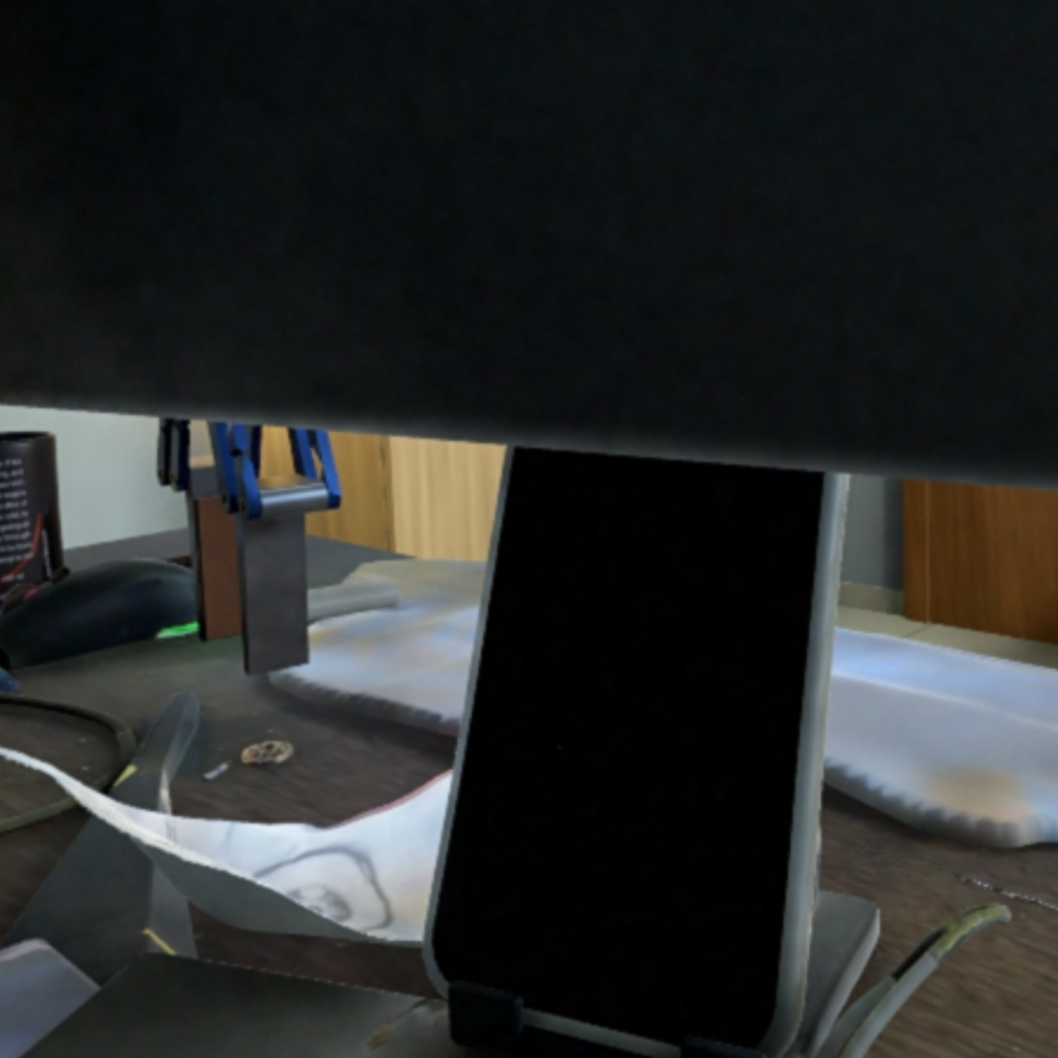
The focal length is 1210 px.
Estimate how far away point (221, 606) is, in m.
0.452
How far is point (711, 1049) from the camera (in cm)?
21.0
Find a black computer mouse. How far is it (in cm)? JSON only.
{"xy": [17, 636], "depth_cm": 56.5}
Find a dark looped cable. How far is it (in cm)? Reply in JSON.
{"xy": [120, 733], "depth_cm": 46.6}
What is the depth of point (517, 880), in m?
0.238
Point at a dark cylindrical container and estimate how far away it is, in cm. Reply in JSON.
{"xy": [12, 496], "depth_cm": 69.8}
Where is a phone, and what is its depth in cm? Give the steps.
Pixel: (615, 869)
Edges: (457, 742), (823, 773)
Size in pixels = sqrt((823 - 457)^2 + (773 - 742)^2) = 367 px
True size: about 7.6 cm
Distance from the camera = focal length * true size / size in pixels = 1210 * 7.6 / 367 = 25.1 cm
